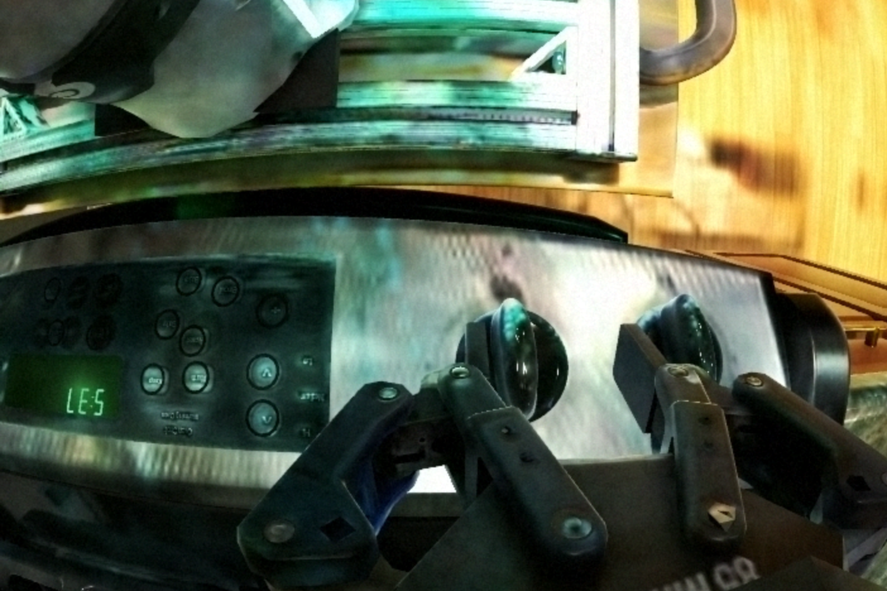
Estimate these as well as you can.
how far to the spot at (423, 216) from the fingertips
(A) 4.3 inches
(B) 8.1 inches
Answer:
B
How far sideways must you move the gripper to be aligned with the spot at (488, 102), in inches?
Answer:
left by 0.6 inches
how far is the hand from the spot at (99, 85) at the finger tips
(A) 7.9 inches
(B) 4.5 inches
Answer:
A
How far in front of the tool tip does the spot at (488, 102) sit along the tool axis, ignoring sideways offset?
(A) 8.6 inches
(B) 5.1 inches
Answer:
B
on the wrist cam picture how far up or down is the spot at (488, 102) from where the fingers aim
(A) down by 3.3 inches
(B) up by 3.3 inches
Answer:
B
